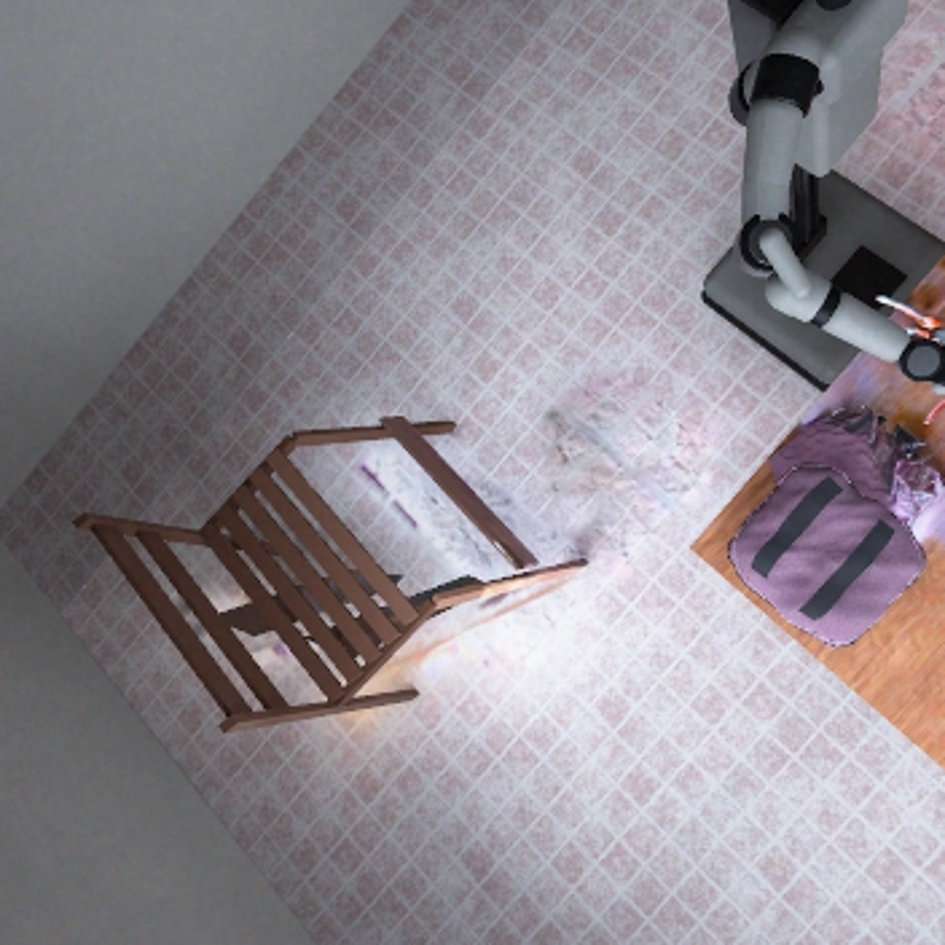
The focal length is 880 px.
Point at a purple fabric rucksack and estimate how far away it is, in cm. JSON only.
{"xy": [833, 557], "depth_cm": 153.9}
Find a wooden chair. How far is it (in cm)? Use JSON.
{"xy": [342, 581], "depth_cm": 224.9}
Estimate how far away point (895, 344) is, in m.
1.28
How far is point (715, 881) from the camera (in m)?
2.36
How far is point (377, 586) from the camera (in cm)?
221.9
